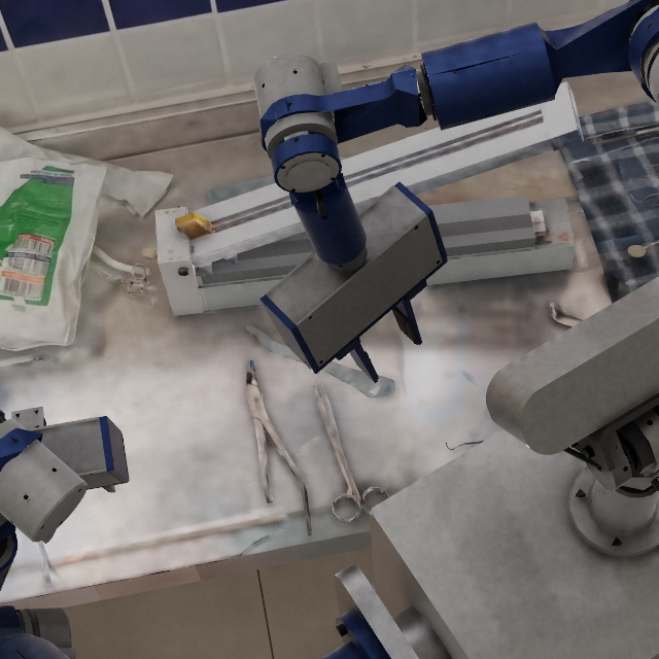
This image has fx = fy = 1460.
Relative to the camera, is the slender metal instrument seen at column 320, row 403 nearer than the surface at column 653, row 512? no
The metal surgical instrument seen at column 256, row 393 — depth (metres)? Number only. 1.47
distance from camera to the surface at column 257, row 542 (metres)? Number only. 1.40
For the log: distance between the slender metal instrument seen at column 320, row 403 and the surface at column 257, row 542 (metres)? Number only. 0.16
At what distance from the camera does the surface at column 515, row 247 appear (metres)? Number only. 1.48
